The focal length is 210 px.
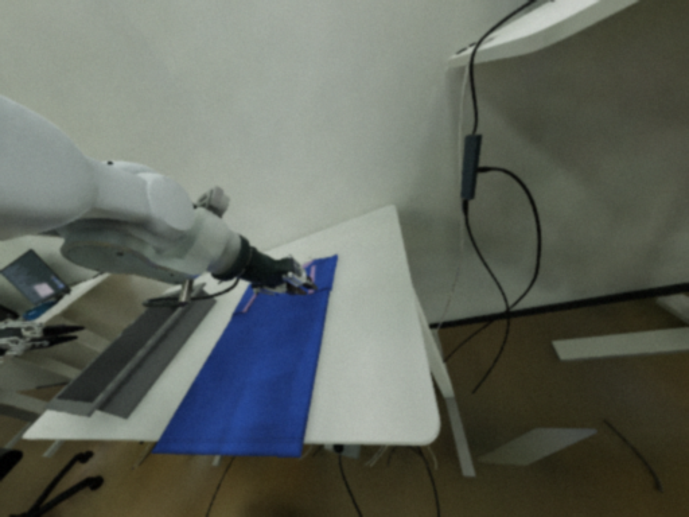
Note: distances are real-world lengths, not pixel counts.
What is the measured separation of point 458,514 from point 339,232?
0.93 m

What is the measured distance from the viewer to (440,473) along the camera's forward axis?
0.72m

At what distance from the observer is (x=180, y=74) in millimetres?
542

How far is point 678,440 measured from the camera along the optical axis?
57.2 centimetres

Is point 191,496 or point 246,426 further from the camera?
point 191,496

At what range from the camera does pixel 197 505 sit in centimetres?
97.3

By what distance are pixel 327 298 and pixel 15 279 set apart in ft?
5.71

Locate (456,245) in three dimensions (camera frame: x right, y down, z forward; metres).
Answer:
(0.406, -0.046, 0.773)

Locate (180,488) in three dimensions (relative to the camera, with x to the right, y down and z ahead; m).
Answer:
(-0.813, 1.141, 1.064)

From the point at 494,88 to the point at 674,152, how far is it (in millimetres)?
497

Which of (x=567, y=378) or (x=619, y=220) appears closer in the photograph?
(x=619, y=220)

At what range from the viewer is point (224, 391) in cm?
41.3

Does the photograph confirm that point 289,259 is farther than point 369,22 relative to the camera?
No

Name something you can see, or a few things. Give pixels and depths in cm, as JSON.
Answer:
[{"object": "laptop", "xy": [24, 272], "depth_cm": 105.2}, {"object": "tub", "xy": [141, 352], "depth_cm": 52.4}, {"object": "polo shirt", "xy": [260, 360], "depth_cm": 43.1}]

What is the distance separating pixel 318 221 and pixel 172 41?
1.826ft

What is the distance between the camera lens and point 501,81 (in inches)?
19.12

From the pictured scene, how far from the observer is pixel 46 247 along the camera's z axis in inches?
40.38

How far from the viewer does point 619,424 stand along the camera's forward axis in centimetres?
63.2
